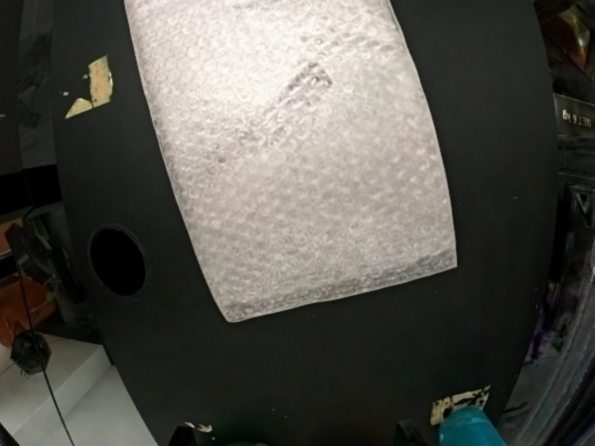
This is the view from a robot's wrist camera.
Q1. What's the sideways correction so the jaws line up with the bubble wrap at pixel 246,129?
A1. Left by 3.1 cm

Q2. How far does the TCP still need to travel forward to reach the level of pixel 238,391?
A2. 16.8 cm

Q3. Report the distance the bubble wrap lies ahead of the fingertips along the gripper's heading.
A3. 10.4 cm

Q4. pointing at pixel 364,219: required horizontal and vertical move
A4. Right by 5.7 cm; up by 9.6 cm

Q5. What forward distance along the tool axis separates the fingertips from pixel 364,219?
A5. 10.5 cm

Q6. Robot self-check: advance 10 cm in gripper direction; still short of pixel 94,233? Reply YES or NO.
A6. YES

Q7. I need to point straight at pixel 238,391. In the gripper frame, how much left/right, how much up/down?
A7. Left by 5.0 cm; down by 9.1 cm

